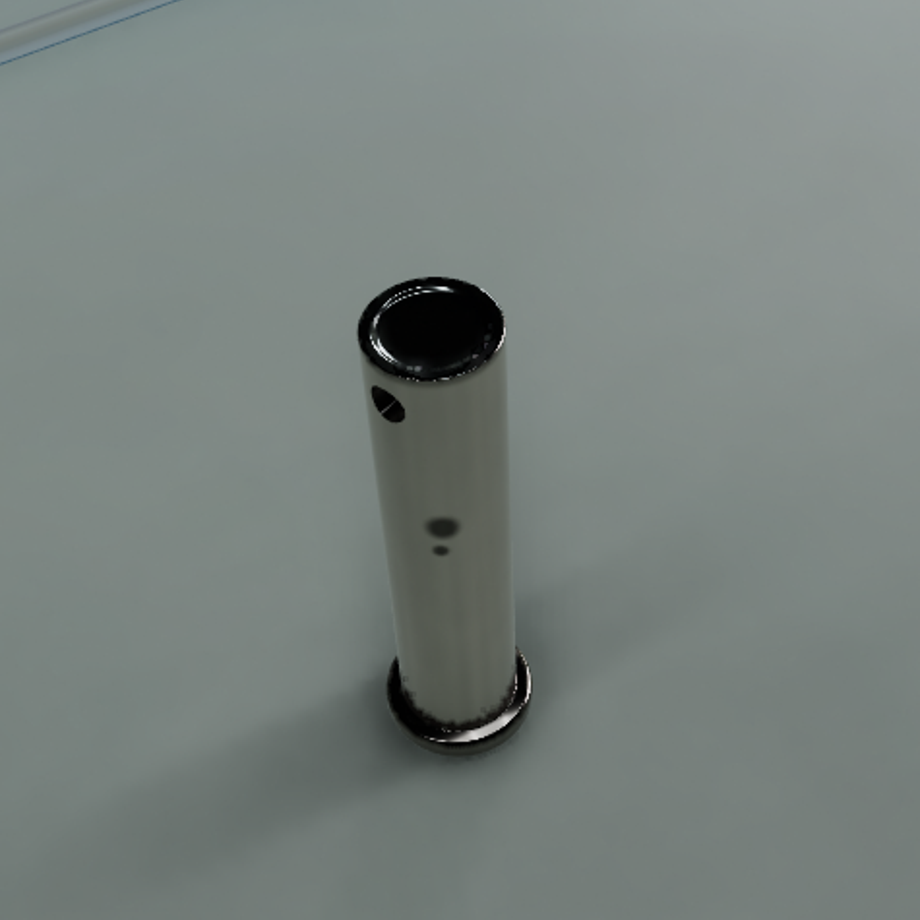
Operator: Let's figure out how wide the silver metal pin is.
Robot: 0.013 metres.
Operator: How far is the silver metal pin from where the picture was taken?
(a) 0.092 metres
(b) 0.164 metres
Robot: (b)
